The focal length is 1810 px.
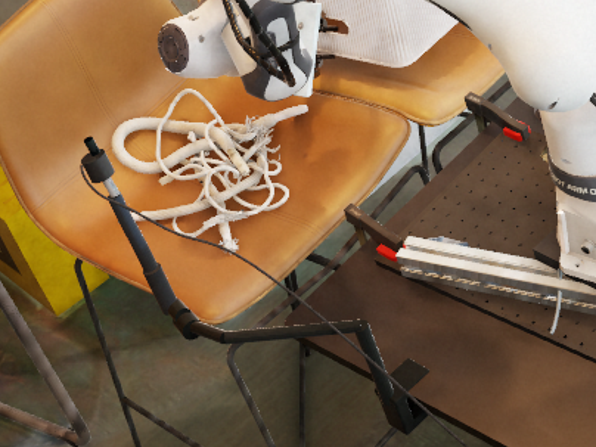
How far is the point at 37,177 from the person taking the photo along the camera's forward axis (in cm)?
271.5

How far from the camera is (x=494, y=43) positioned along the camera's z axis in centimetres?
202.3

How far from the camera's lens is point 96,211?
8.968 ft

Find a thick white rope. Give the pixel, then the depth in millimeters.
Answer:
(132, 161), 2780 millimeters

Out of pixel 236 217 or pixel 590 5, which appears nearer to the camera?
pixel 590 5

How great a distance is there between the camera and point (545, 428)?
7.127 ft

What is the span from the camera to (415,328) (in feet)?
7.72

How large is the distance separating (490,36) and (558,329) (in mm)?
434

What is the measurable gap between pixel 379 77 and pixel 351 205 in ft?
1.11

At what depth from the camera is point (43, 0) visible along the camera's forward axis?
270.2cm

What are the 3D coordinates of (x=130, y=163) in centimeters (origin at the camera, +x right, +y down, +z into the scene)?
(-25.7, -9.3, 278.0)

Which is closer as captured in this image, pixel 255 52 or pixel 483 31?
pixel 483 31

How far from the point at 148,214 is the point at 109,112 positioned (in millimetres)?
214

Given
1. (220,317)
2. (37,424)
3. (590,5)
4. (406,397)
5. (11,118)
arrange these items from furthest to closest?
(37,424) > (11,118) > (220,317) > (406,397) > (590,5)

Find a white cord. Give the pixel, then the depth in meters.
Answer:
[253,134], 2.723 meters

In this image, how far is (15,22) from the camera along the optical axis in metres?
2.67

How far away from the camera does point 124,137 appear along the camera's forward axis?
2805 mm

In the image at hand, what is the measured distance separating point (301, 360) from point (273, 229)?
31.43 inches

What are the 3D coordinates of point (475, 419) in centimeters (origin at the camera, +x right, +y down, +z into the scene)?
(21.7, 23.9, 221.2)
